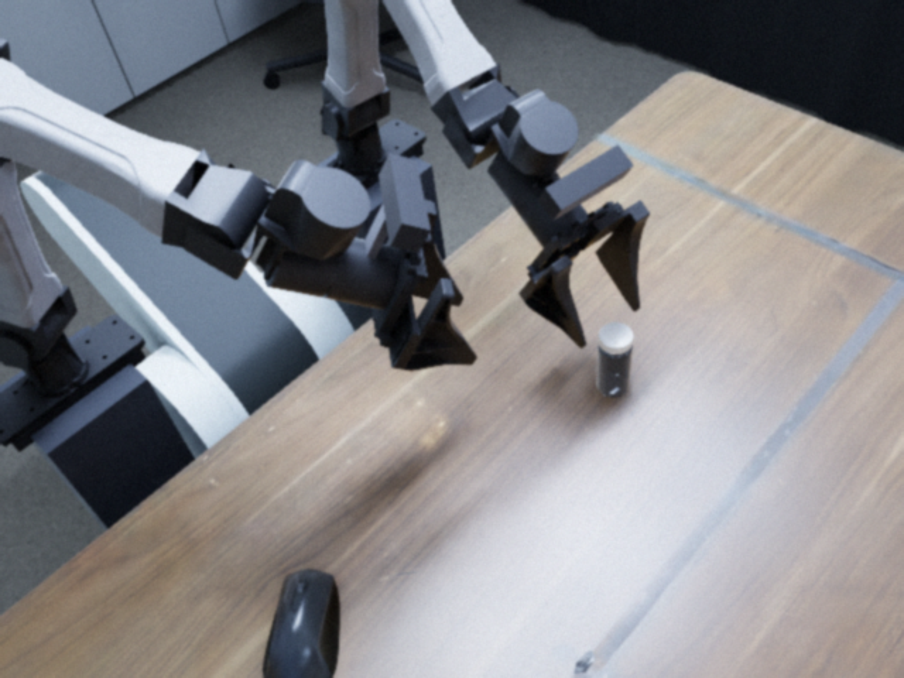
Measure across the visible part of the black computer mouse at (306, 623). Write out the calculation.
Real size ≈ 6.4 cm
Endpoints: (272, 621), (340, 626)
Apparent size = √((340 − 272)² + (626 − 621)²) = 68 px
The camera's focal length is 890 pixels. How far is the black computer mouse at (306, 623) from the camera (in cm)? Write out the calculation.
Distance from the camera = focal length × real size / apparent size = 890 × 6.4 / 68 = 83.8 cm
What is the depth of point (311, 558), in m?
0.893
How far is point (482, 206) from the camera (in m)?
2.523
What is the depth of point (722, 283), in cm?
107.7
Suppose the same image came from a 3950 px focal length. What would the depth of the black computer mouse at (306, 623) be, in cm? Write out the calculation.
Distance from the camera = focal length × real size / apparent size = 3950 × 6.4 / 68 = 371.8 cm
